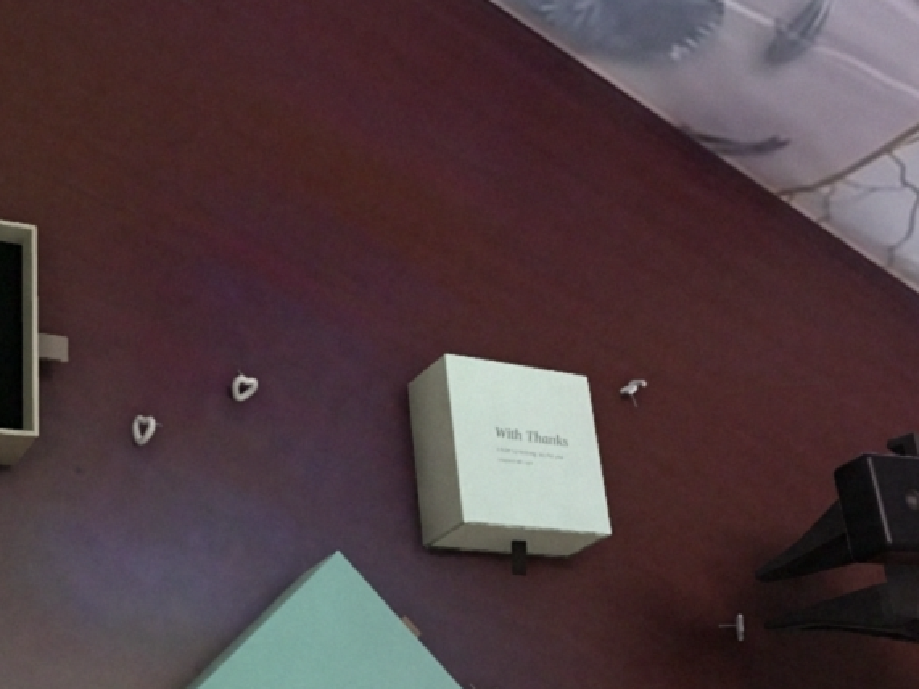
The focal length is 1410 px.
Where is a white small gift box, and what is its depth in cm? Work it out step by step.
Location: (506, 486)
Endpoints: (499, 362), (520, 574)
Size in the image = √((520 - 499)² + (574 - 362)²) = 213 px
Physical size ≈ 9.7 cm
Distance from the camera = focal length × physical size / size in the image = 1410 × 9.7 / 213 = 64.2 cm
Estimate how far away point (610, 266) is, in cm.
77.5
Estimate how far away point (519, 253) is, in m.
0.74
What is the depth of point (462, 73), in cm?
77.1
